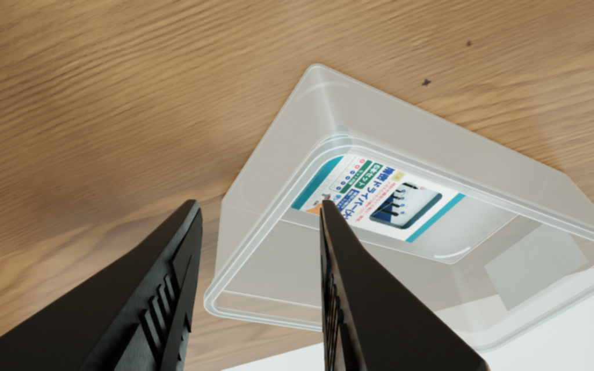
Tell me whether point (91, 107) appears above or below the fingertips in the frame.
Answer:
above
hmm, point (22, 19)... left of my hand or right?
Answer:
left
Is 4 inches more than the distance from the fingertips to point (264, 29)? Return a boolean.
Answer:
false
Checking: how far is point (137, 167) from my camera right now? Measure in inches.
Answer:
around 14.2 inches
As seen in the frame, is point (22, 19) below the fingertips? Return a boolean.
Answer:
false
